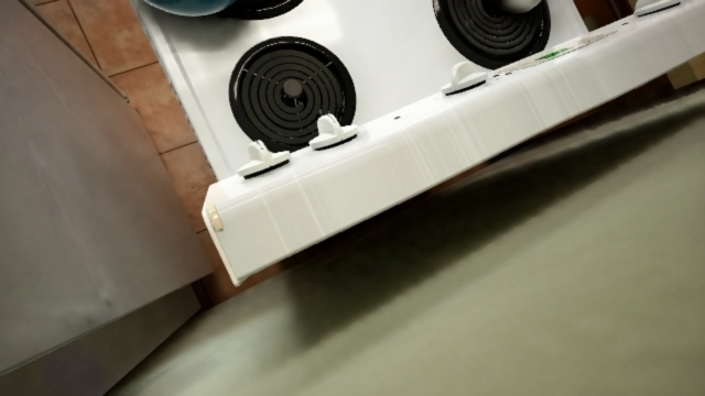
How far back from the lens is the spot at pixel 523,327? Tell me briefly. Close to 18.7 cm.
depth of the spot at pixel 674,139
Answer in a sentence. Its depth is about 42.9 cm.
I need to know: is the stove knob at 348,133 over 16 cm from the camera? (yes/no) yes
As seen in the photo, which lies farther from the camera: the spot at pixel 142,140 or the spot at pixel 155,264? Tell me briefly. Probably the spot at pixel 142,140.
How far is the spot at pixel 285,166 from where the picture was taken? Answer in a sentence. It's roughly 29.0 cm from the lens.
